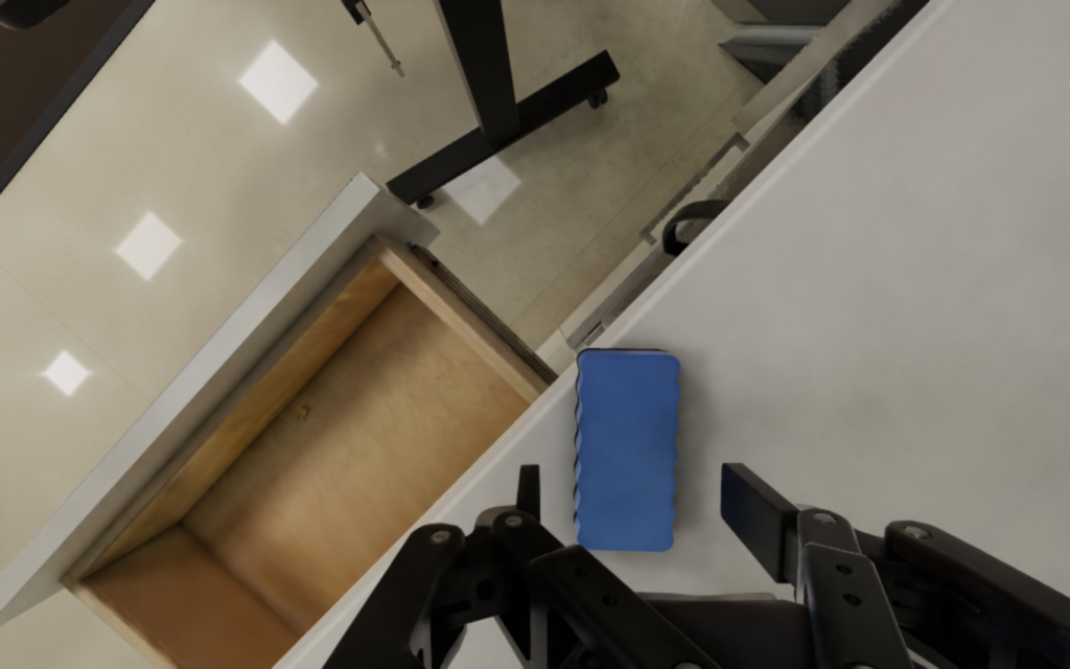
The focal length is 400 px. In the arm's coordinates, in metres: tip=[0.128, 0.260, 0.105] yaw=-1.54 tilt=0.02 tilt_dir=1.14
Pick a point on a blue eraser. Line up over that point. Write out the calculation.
Blue eraser: at (646, 460)
Going straight down, the gripper lands at: (606, 437)
Offset right in the picture ≈ 0.021 m
Offset up in the picture ≈ -0.013 m
Picture right, in the arm's axes = (cos(yaw), sin(yaw)) = (cos(-1.54), sin(-1.54)) = (0.031, -1.000)
Picture up, in the arm's axes = (-sin(yaw), cos(yaw)) = (1.000, 0.031)
Move = offset right × picture right + offset up × picture up = 0.021 × (0.031, -1.000) + (-0.013) × (1.000, 0.031) = (-0.012, -0.021) m
New position = tip + move = (0.128, 0.260) + (-0.012, -0.021) = (0.116, 0.239) m
Length of the move = √((-0.012)² + (-0.021)²) = 0.024 m
Lined up already (within 0.02 m)? 0.024 ≥ 0.02, so no
